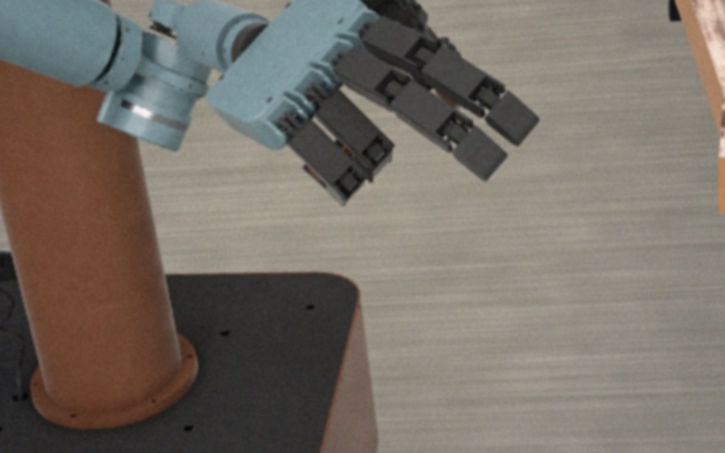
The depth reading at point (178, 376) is 158 cm.
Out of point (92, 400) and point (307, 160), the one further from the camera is point (92, 400).
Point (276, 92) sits 87 cm from the camera.
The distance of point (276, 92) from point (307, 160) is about 5 cm.
